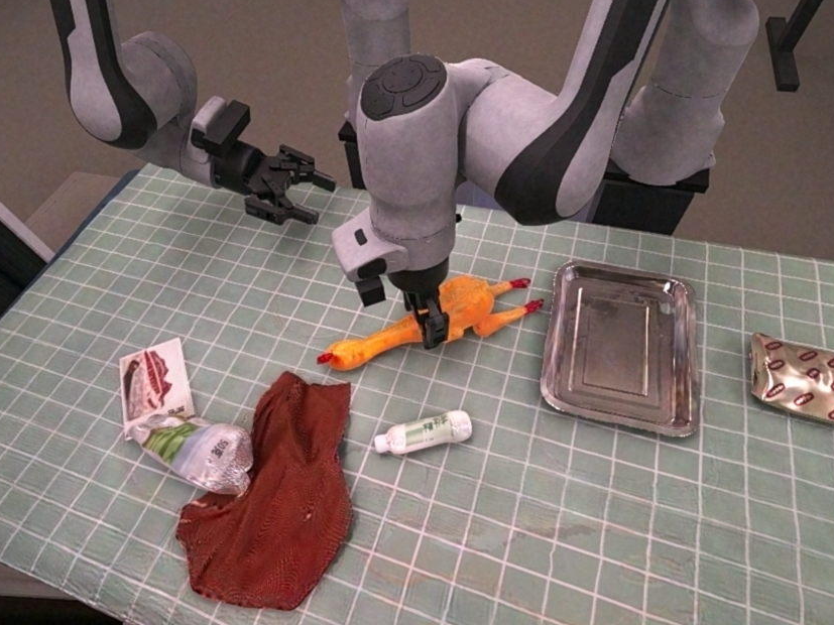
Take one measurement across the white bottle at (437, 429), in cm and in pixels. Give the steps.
True size ≈ 10.5 cm
Edge pixels: (386, 441), (470, 423)
Size in pixels = √((470 - 386)² + (441 - 423)²) = 86 px
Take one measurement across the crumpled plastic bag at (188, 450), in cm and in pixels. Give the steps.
True size ≈ 7.3 cm
Edge pixels: (183, 477), (196, 418)
Size in pixels = √((196 - 183)² + (477 - 418)²) = 60 px
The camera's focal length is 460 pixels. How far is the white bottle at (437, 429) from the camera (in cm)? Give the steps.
Distance = focal length · true size / size in pixels = 460 · 10.5 / 86 = 56.2 cm
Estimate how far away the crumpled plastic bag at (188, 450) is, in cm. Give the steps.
Distance = focal length · true size / size in pixels = 460 · 7.3 / 60 = 56.0 cm
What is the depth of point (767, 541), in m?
0.49
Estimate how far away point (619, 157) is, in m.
0.80
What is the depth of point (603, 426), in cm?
57.7
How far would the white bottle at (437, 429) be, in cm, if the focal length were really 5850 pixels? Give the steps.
Distance = focal length · true size / size in pixels = 5850 · 10.5 / 86 = 714.2 cm
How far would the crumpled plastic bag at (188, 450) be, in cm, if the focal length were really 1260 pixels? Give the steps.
Distance = focal length · true size / size in pixels = 1260 · 7.3 / 60 = 153.3 cm
